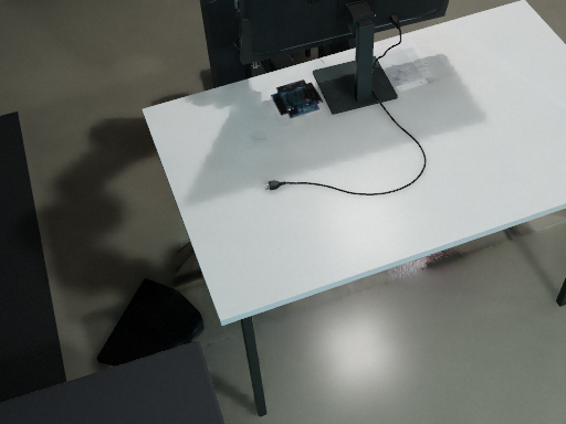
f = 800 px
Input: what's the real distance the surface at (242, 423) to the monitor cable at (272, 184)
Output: 2.9 ft.
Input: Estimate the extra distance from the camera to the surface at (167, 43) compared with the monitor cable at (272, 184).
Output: 5.2 ft.
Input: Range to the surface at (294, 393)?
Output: 9.2 ft.
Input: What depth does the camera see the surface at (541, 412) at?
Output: 8.9 ft.
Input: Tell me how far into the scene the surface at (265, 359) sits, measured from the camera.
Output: 9.5 ft.
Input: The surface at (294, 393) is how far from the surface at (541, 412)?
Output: 2.8 ft.
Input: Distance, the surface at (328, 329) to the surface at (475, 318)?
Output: 1.8 ft.
